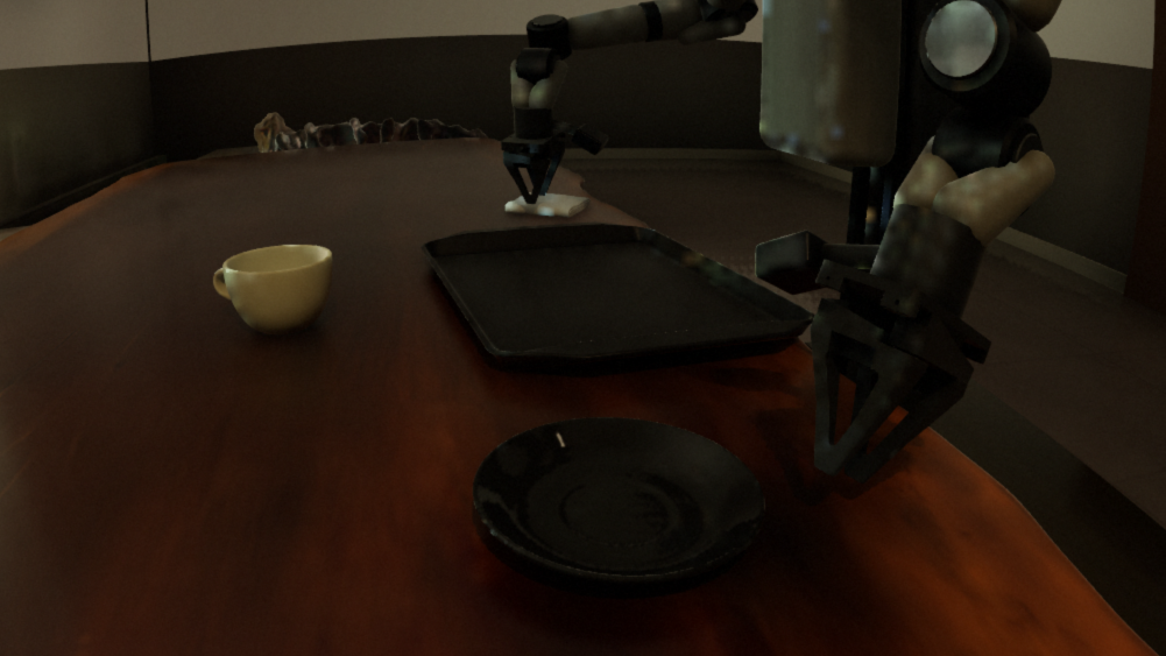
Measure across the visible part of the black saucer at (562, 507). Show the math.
True size: about 15.2 cm
Edge pixels: (474, 500), (764, 500)
Apparent size = 764 - 474 = 290 px
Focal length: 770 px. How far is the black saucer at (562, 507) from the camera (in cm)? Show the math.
Depth = focal length * true size / apparent size = 770 * 15.2 / 290 = 40.4 cm
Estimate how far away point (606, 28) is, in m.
1.066
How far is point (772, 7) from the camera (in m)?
0.741
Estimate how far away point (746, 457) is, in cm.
45.7
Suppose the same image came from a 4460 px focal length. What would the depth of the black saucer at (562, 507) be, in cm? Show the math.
Depth = focal length * true size / apparent size = 4460 * 15.2 / 290 = 233.8 cm
